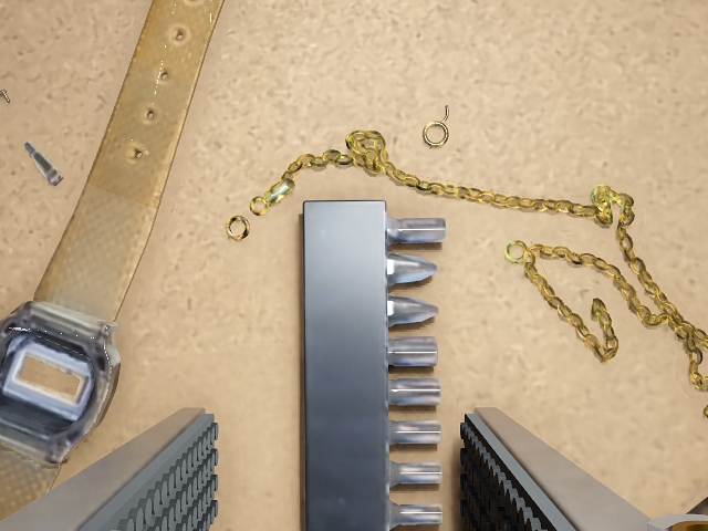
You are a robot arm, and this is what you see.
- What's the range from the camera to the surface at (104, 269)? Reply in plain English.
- It's 16.0cm away.
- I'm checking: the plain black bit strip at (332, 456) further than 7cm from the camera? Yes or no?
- yes
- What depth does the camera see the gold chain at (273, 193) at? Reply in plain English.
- Depth: 15.9cm.
